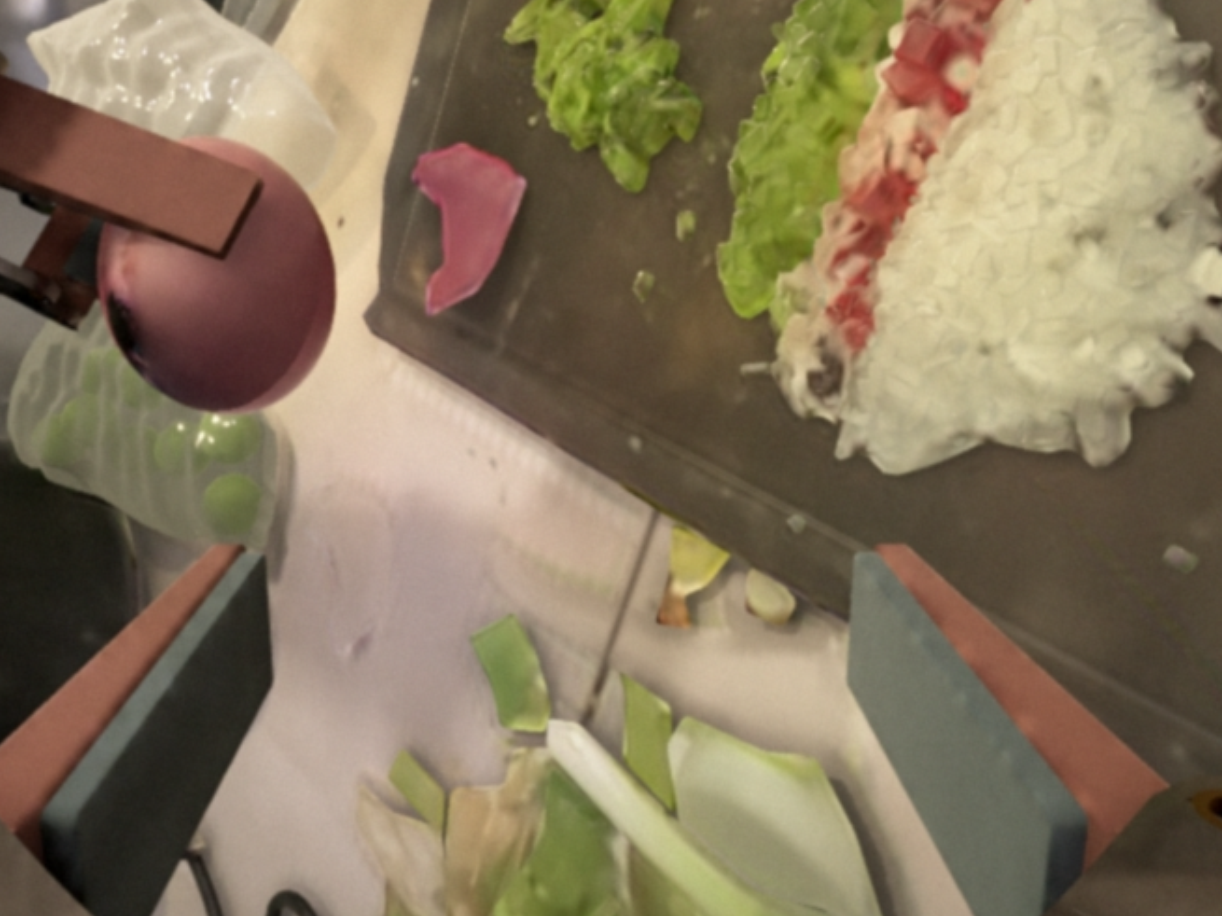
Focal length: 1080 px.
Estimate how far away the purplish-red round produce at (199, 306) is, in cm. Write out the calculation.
Real size ≈ 5.7 cm
Edges: (140, 374), (304, 189)
Size in pixels = √((304 - 140)² + (374 - 189)²) = 247 px
Distance = focal length × real size / size in pixels = 1080 × 5.7 / 247 = 24.9 cm
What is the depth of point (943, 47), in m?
0.238
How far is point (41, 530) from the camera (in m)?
0.490
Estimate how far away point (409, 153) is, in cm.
37.7
